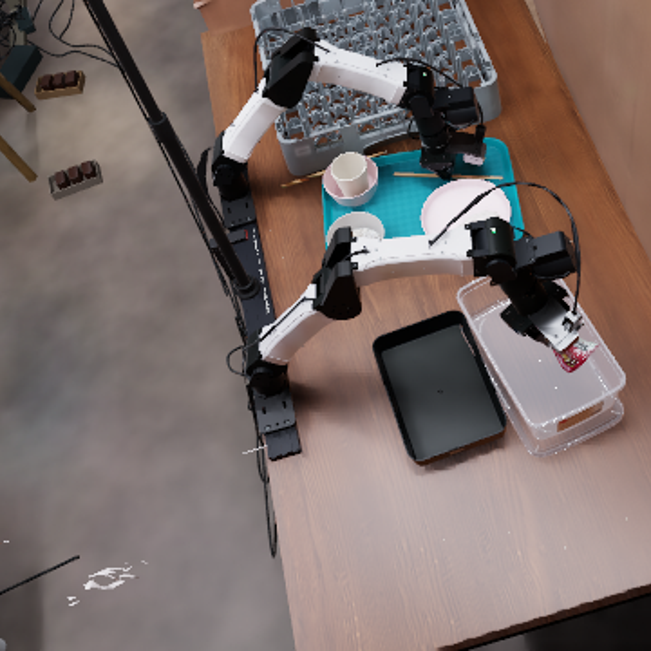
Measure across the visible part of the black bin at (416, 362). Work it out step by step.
Real size ~ 18.8 cm
Edges: (391, 404), (486, 370)
Size in pixels = sqrt((486 - 391)**2 + (404 - 370)**2) = 101 px
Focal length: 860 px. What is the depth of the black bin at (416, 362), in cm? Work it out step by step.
Depth = focal length * real size / size in pixels = 860 * 18.8 / 101 = 160.1 cm
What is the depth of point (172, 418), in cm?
253.7
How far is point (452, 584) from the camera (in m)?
1.424
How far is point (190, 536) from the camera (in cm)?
234.3
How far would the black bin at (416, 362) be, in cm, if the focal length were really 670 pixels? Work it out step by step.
Depth = focal length * real size / size in pixels = 670 * 18.8 / 101 = 124.7 cm
